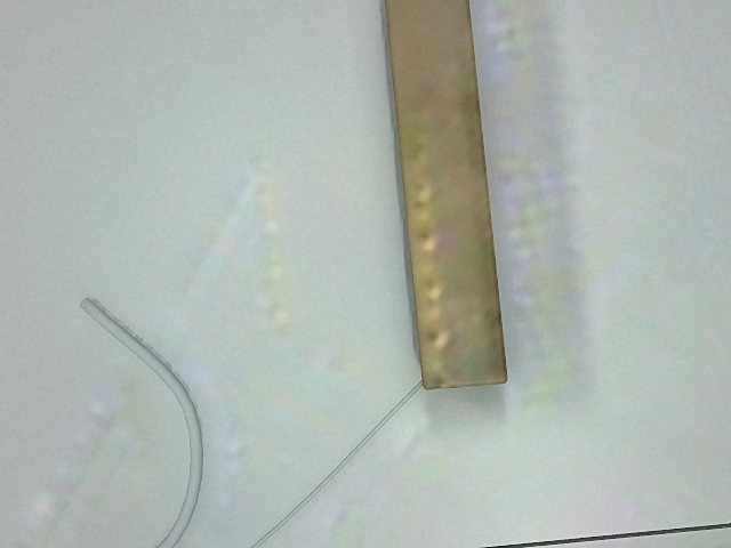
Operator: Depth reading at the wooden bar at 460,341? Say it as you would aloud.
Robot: Two hundred seventy-two millimetres.
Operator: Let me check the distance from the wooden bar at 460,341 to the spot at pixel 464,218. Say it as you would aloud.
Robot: Forty-three millimetres.
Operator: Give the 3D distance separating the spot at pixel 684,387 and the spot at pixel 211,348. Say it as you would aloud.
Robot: One hundred eighty-two millimetres.
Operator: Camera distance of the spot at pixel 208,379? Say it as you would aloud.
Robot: Three hundred nine millimetres.
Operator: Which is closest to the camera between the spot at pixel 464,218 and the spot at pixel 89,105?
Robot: The spot at pixel 464,218.
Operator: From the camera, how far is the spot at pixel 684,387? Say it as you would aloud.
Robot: Two hundred ninety millimetres.
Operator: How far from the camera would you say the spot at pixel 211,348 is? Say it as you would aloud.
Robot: Three hundred nine millimetres.
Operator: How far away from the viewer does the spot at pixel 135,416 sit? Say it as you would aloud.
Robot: Three hundred twelve millimetres.
